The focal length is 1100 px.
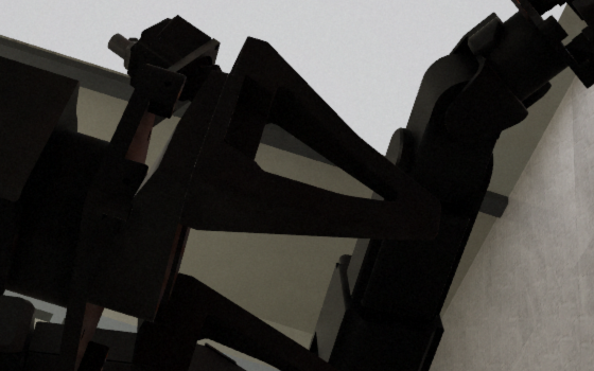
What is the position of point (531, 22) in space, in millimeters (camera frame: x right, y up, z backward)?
(173, 120, -806)

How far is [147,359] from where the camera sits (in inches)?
15.76

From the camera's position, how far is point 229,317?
1.378 ft

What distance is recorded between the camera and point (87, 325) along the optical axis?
36.8cm

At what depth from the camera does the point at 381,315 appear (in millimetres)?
914

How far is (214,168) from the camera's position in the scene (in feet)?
0.97

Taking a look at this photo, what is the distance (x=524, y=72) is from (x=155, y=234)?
55.5 cm

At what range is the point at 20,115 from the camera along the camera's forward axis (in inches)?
13.43

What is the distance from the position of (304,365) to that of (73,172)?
12.2 centimetres

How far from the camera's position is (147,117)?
35.1cm

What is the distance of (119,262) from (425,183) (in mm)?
555

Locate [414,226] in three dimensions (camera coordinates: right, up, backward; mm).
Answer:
(35, -12, -327)

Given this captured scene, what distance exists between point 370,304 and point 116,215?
2.014 feet

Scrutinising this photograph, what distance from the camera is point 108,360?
36.69 inches

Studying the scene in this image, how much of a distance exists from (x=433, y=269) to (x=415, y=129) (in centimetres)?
11.7

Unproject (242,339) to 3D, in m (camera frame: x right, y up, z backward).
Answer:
(-0.021, -0.058, -0.418)

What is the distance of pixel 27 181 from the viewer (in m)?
0.33
